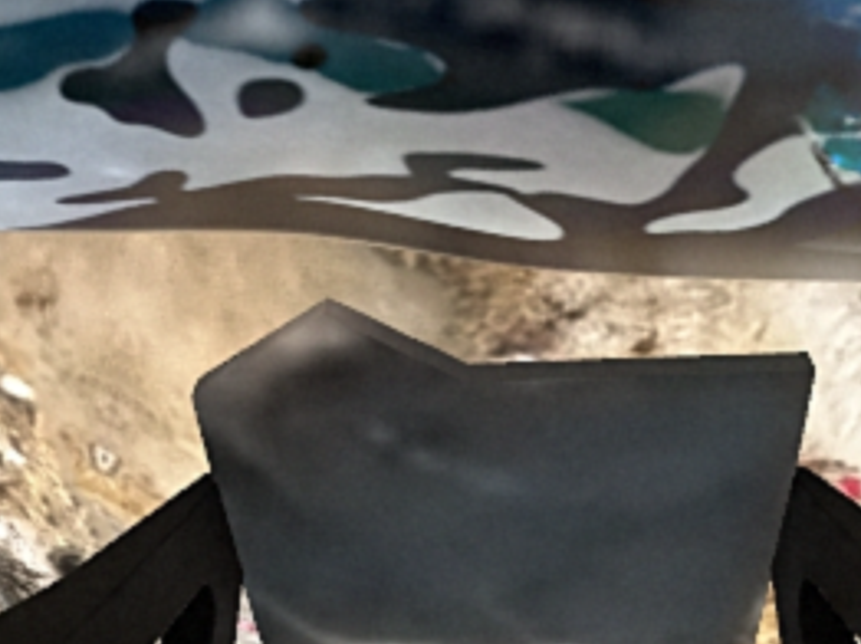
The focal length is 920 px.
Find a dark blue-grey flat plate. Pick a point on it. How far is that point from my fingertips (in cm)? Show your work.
Where the fingertips would meet: pixel (505, 509), depth ≈ 11.6 cm
Dark blue-grey flat plate: pixel (655, 504), depth ≈ 10.9 cm
Forward = object depth − fingertip depth = 10.9 − 11.6 = -0.7 cm
Right of the fingertips ≈ 1.8 cm
Down from the fingertips ≈ -0.2 cm
Distance = √(forward² + right² + down²) = √((-0.7)² + 1.8² + (-0.2)²) = 1.9 cm
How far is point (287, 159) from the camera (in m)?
0.15
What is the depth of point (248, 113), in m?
0.13
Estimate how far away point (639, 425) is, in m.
0.10
